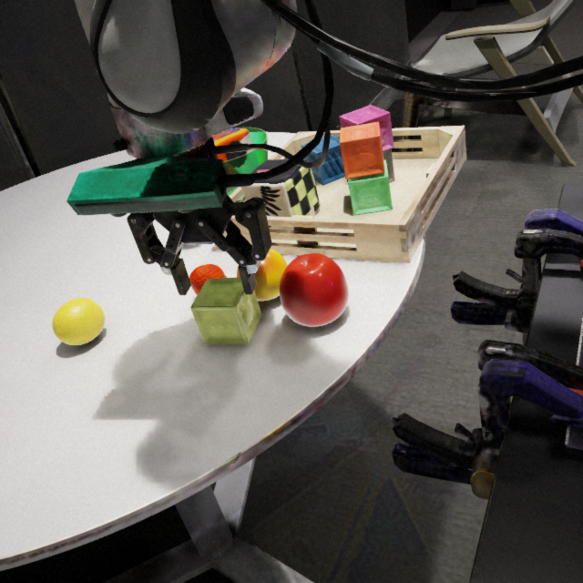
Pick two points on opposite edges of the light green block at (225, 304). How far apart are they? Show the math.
True span: about 7.4 cm
Edges: (225, 278), (225, 344)
Apparent span = 344 - 278 = 66 px
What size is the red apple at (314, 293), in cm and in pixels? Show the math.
True span: about 7.9 cm
Edges: (314, 253), (314, 327)
Apparent span = 327 - 253 = 74 px
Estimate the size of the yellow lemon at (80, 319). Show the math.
True span: about 5.9 cm
Edges: (60, 340), (96, 303)
Apparent span = sqrt((96 - 60)^2 + (340 - 303)^2) = 52 px
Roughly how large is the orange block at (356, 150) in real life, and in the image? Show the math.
True span: about 5.4 cm
Edges: (341, 153), (382, 147)
Apparent span = sqrt((382 - 341)^2 + (153 - 147)^2) = 41 px
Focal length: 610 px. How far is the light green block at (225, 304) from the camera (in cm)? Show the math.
Distance from the camera = focal length * true span / apparent span = 610 * 7.4 / 66 = 68.4 cm
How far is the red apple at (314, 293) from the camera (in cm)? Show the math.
Distance from the camera = focal length * true span / apparent span = 610 * 7.9 / 74 = 65.1 cm
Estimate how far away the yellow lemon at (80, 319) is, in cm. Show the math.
Distance from the camera = focal length * true span / apparent span = 610 * 5.9 / 52 = 69.2 cm
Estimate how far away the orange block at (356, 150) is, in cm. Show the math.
Distance from the camera = focal length * true span / apparent span = 610 * 5.4 / 41 = 80.3 cm
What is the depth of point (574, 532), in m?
0.400
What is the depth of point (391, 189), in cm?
89.9
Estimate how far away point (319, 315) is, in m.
0.639
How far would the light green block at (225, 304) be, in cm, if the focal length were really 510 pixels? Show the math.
Distance from the camera = focal length * true span / apparent span = 510 * 7.4 / 66 = 57.2 cm
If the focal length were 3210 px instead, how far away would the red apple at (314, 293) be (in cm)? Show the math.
Distance from the camera = focal length * true span / apparent span = 3210 * 7.9 / 74 = 342.7 cm
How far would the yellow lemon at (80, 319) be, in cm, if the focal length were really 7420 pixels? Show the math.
Distance from the camera = focal length * true span / apparent span = 7420 * 5.9 / 52 = 841.9 cm
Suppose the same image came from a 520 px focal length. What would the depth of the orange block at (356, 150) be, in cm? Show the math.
Distance from the camera = focal length * true span / apparent span = 520 * 5.4 / 41 = 68.5 cm
